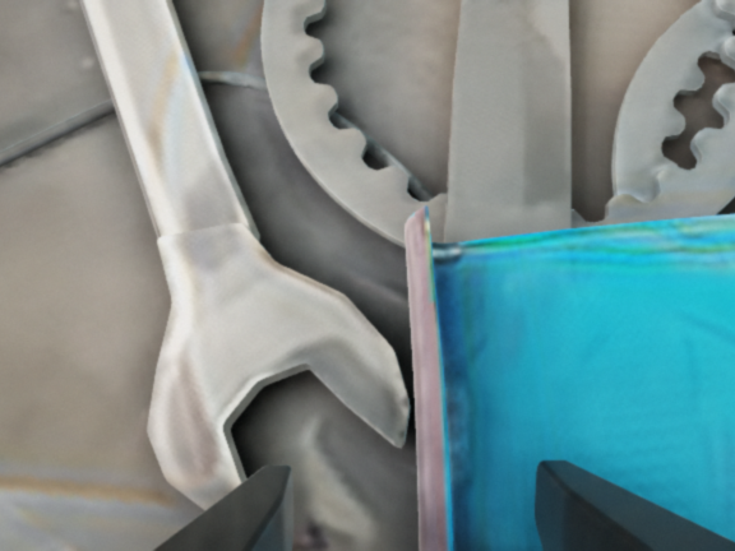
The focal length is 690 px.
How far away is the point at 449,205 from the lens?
142mm

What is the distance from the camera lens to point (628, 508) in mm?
84

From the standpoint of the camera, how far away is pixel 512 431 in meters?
0.125

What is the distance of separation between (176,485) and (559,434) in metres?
0.070

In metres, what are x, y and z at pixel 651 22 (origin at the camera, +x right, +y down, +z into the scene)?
(0.067, -0.060, 0.164)

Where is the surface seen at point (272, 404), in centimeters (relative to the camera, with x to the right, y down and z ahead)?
(-1.9, 2.6, 13.9)

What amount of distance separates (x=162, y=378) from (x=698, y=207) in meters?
0.113

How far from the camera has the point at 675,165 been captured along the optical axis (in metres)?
0.149

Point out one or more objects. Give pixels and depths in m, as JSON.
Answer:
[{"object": "silver open-end wrench", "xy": [215, 273], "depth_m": 0.137}]

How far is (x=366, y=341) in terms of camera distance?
0.436 ft

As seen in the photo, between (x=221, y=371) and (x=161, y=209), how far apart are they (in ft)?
0.120

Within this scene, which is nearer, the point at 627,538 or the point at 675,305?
the point at 627,538

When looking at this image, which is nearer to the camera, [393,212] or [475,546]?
[475,546]

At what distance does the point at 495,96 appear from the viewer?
0.490ft

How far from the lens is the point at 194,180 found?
0.473 ft

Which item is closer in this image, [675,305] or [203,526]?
[203,526]

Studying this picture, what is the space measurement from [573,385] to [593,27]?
8.8 centimetres

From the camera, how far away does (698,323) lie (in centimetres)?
13.3
